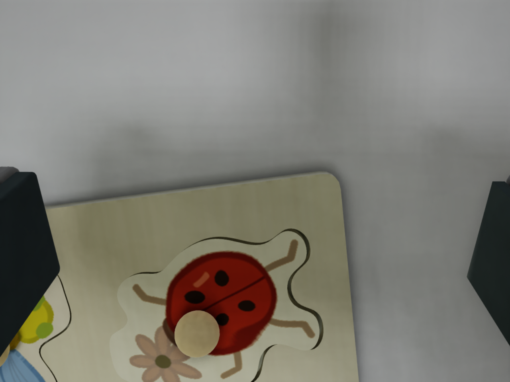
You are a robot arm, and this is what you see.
[request] Is my end effector aligned on the spot at pixel x=317, y=283 inside 3 cm?
[reply] No.
[request] Within 2 cm, is the end effector aimed at the spot at pixel x=308, y=279?
[reply] No.
[request] how far is the hand from the spot at pixel x=152, y=314 at the finger tips
[reply] 6.5 cm.
